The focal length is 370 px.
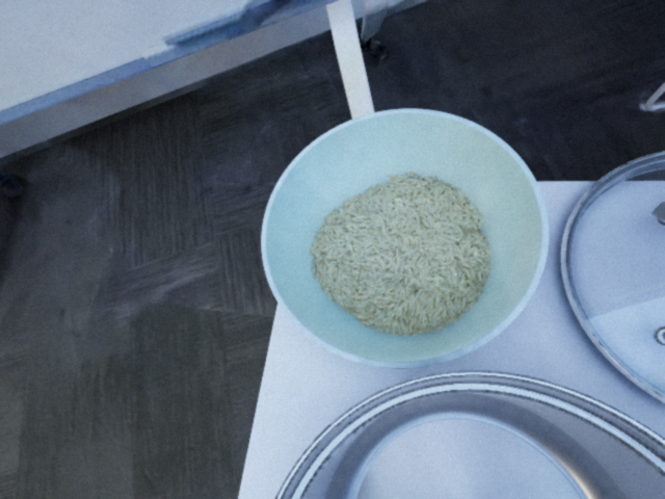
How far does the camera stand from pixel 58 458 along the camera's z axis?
94.0 cm

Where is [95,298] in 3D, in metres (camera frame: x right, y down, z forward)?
(-0.698, 0.145, 1.089)

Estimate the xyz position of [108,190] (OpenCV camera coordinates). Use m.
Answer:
(-0.744, -0.195, 1.231)

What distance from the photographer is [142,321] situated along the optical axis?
3.363 ft

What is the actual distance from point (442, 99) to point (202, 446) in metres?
1.102

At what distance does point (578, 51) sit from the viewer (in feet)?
3.324

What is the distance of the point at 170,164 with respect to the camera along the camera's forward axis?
1.208 metres

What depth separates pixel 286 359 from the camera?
0.858 ft

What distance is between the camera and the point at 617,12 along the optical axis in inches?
40.45

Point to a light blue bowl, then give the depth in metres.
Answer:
(425,143), 0.237 metres

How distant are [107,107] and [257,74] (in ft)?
1.849

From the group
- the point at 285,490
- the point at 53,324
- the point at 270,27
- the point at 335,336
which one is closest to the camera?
the point at 285,490

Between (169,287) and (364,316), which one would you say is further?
(169,287)

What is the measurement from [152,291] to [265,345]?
0.389 metres

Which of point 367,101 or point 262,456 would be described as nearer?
point 262,456

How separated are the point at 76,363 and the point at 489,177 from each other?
3.914ft

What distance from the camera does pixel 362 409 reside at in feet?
0.485

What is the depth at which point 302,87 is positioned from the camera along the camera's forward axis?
1195 millimetres
